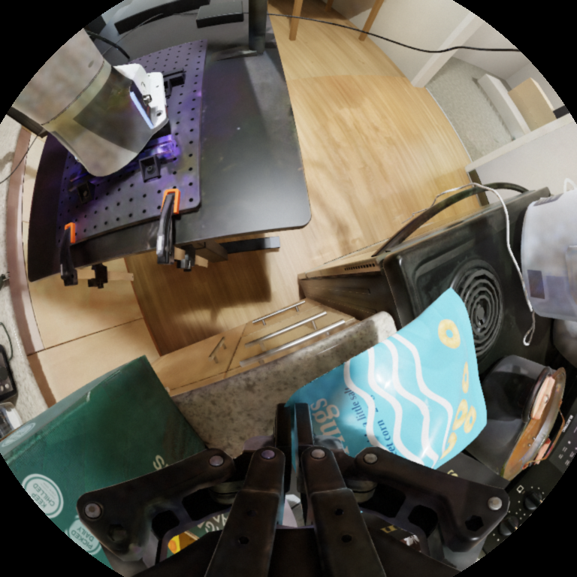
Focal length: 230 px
**Which is the far one, the spot at pixel (161,367) or the spot at pixel (489,226)?**
The spot at pixel (161,367).

**What's the depth of the spot at pixel (224,64) in this frame? A rough figure will do.**
Approximately 29 cm.

**Please determine how far apart the spot at pixel (488,220) and the spot at pixel (161,367) are. A rough figure will do.**
Approximately 102 cm.

**What is the distance between the camera and the spot at pixel (237,49)? A rough figure will do.**
Approximately 28 cm.

**Tell me the distance from the viewpoint to the spot at pixel (488,220). A rough figure will do.**
Approximately 29 cm.

**What's the z-distance of the spot at pixel (306,206) from the camera? A rough figure will do.**
Approximately 31 cm.

**The spot at pixel (125,211) closer than 50 cm to the lens? True or false?**
True.

